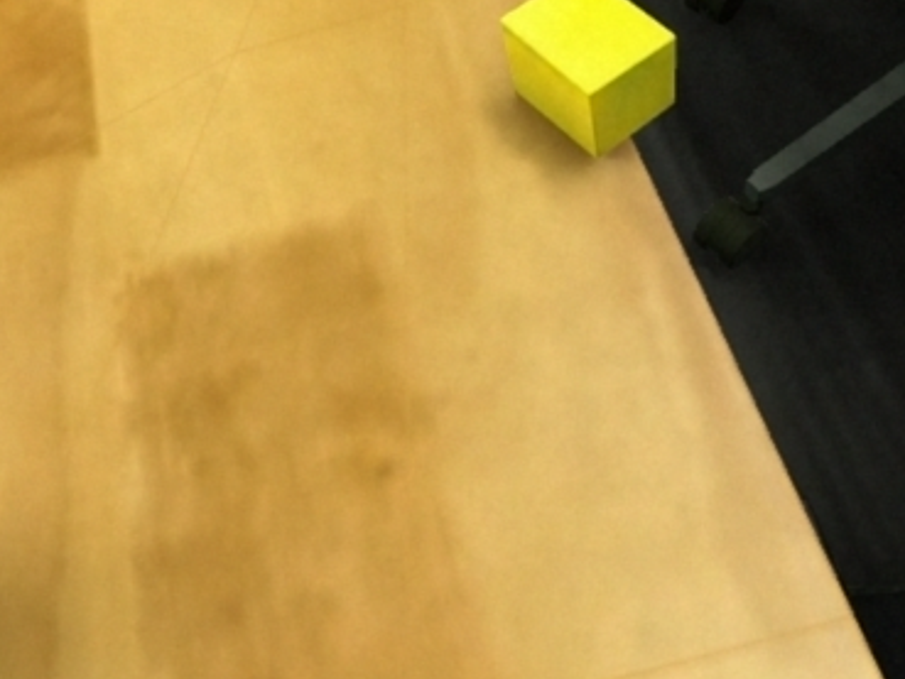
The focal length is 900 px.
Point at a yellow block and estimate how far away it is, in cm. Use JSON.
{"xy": [589, 74], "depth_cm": 21.8}
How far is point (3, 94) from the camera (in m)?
0.287
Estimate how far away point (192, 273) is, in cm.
24.4
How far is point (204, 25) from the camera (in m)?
0.289
